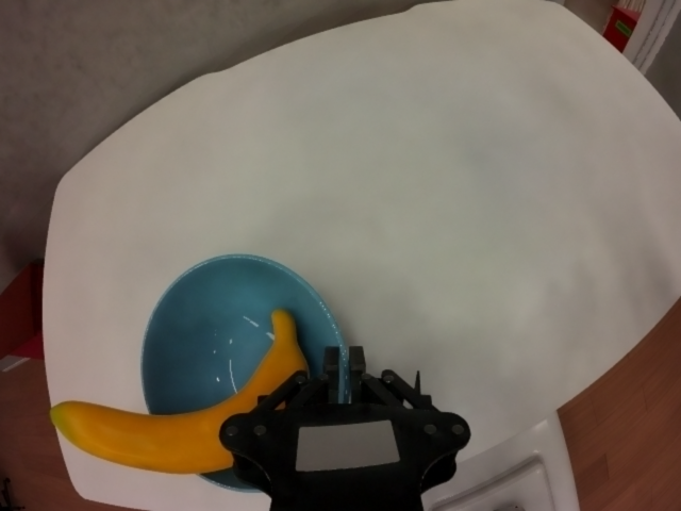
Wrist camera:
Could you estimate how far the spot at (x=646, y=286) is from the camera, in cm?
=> Approximately 19.2 cm
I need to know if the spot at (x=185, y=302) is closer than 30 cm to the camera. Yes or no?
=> Yes
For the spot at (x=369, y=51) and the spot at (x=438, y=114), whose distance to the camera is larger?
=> The spot at (x=369, y=51)
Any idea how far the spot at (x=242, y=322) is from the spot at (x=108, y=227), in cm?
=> Approximately 28.6 cm
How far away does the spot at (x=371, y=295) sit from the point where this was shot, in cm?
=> Approximately 24.2 cm
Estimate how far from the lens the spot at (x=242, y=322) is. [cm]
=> Approximately 22.2 cm
